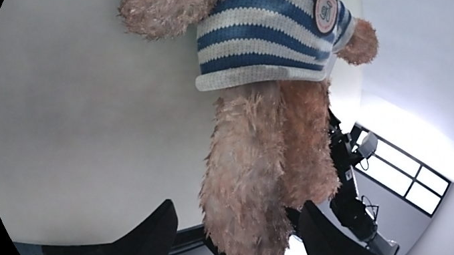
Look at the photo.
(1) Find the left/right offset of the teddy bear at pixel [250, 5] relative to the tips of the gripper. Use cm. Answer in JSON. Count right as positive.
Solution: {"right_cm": 0.6}
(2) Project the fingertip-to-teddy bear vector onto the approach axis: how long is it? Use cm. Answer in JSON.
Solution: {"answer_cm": 0.8}
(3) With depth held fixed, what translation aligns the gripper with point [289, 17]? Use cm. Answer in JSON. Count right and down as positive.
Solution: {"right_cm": 2.6, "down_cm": -10.9}
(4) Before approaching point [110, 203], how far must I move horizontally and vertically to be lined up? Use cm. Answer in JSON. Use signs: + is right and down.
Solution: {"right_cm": -13.4, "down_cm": 4.3}
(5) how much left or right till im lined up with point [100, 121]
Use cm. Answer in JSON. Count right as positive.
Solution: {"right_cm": -10.4}
